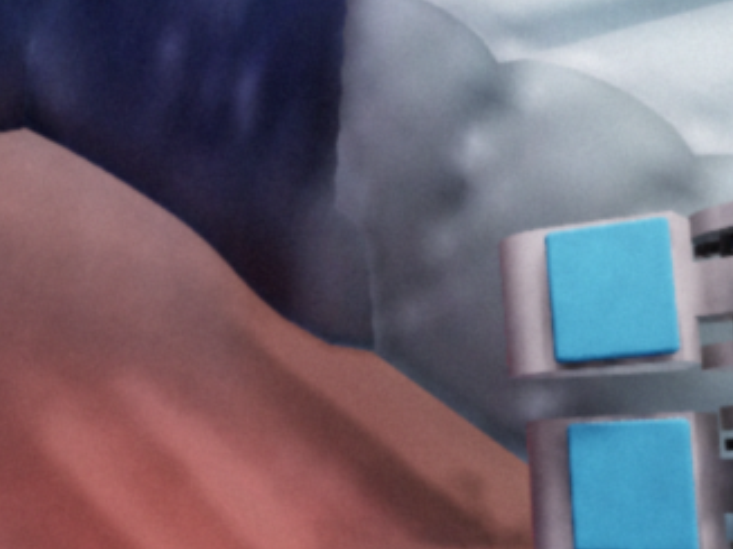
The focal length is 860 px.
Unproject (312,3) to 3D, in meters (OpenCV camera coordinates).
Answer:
(-0.016, -0.068, 0.237)

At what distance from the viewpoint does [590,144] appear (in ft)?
0.606

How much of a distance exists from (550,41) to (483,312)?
0.062m

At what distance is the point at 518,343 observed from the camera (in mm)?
154

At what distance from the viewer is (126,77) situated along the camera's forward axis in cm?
29.4

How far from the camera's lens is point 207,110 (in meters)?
0.279

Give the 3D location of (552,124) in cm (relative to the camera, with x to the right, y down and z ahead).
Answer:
(3.5, -2.8, 18.9)

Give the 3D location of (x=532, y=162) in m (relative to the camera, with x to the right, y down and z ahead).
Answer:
(0.033, -0.022, 0.195)

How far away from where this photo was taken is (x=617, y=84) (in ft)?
0.583

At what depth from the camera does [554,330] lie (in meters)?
0.150

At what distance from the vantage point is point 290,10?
0.244 metres

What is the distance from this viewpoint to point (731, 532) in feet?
0.643

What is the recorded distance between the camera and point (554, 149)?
190 mm
